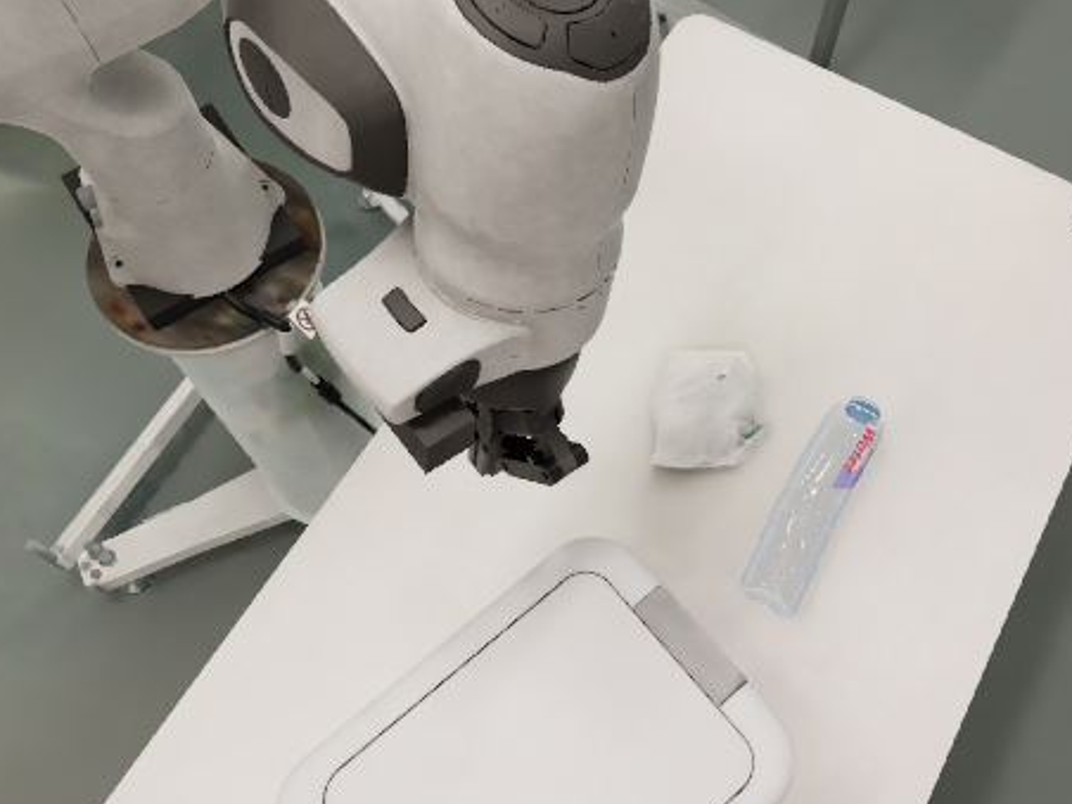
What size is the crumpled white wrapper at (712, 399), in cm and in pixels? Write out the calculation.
True span ≈ 11.2 cm
Opposite edges: (712, 351), (712, 466)
Apparent span = 466 − 351 = 115 px
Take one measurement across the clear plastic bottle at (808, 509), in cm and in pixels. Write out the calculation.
True span ≈ 20.6 cm
Opposite edges: (761, 608), (858, 405)
Apparent span = √((858 − 761)² + (608 − 405)²) = 225 px
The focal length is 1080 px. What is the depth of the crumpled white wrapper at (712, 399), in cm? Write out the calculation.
Depth = focal length × true span / apparent span = 1080 × 11.2 / 115 = 105.2 cm
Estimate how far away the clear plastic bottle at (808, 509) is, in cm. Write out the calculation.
Depth = focal length × true span / apparent span = 1080 × 20.6 / 225 = 98.9 cm
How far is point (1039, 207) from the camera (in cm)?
116.4
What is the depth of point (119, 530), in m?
1.737
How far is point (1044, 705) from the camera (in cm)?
168.1
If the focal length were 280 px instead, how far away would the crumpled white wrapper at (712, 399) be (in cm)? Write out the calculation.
Depth = focal length × true span / apparent span = 280 × 11.2 / 115 = 27.3 cm
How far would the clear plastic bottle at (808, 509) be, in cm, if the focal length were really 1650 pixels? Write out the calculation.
Depth = focal length × true span / apparent span = 1650 × 20.6 / 225 = 151.1 cm
